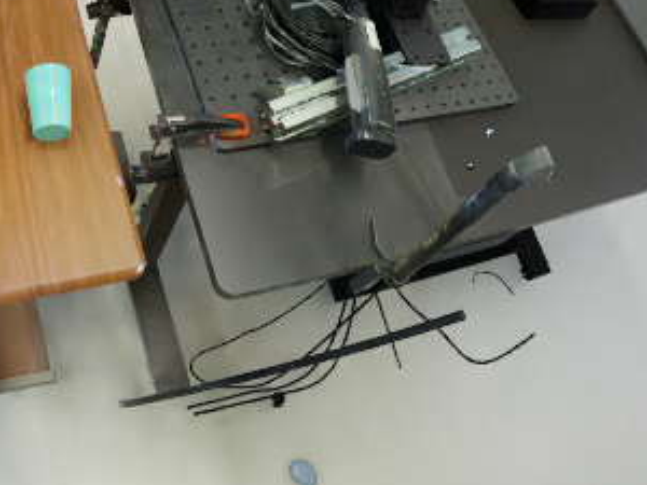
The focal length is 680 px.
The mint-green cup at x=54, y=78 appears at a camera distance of 2.0 ft.
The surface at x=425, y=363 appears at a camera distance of 5.3 ft.
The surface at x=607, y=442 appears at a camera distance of 5.7 ft.
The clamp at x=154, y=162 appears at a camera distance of 2.4 ft.
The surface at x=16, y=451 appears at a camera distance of 3.9 ft.
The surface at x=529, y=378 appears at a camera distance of 5.6 ft.
